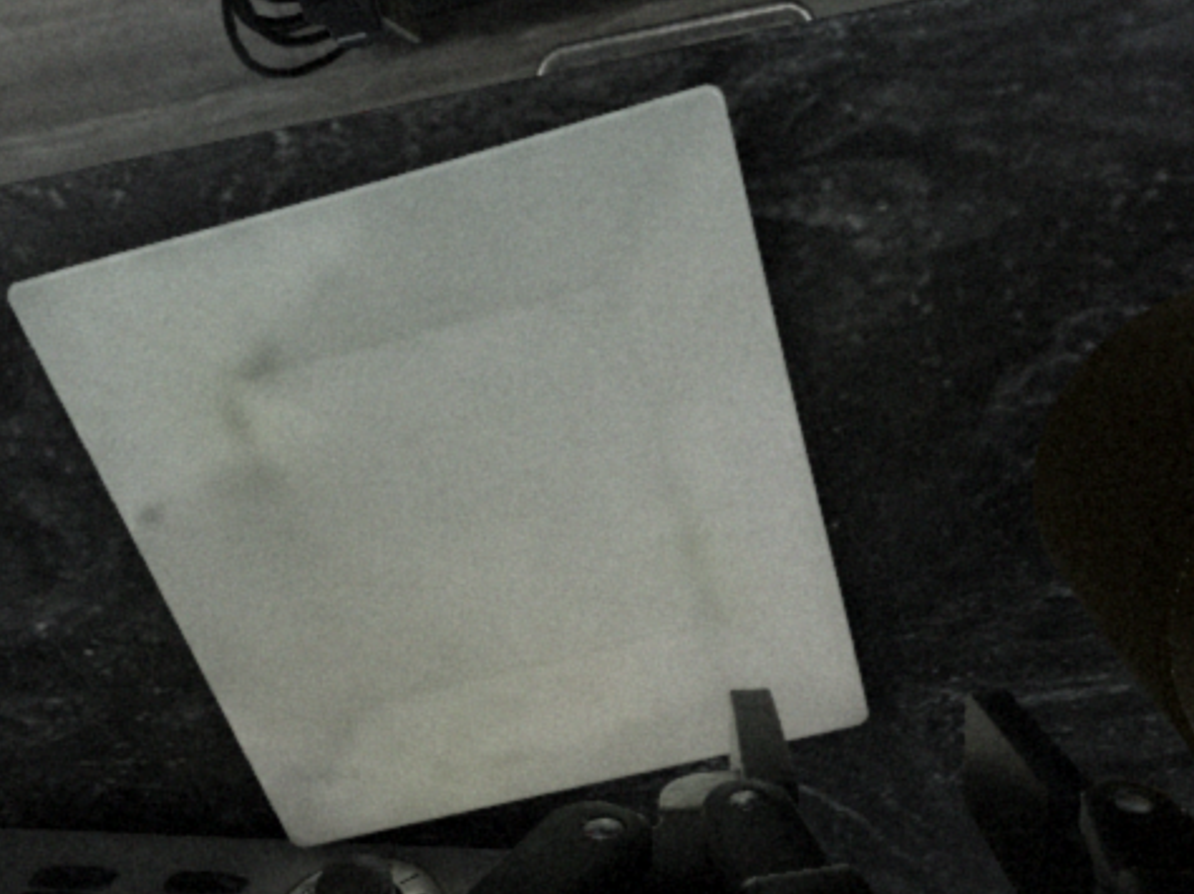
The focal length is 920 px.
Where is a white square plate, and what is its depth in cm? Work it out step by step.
Pixel: (583, 454)
Edges: (156, 583), (793, 401)
Apparent size = √((793 - 156)² + (583 - 401)²) = 662 px
Actual size ≈ 18.3 cm
Distance from the camera = focal length · actual size / apparent size = 920 · 18.3 / 662 = 25.4 cm
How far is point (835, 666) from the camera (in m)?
0.266
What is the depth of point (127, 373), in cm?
23.7
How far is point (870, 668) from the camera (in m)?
0.285
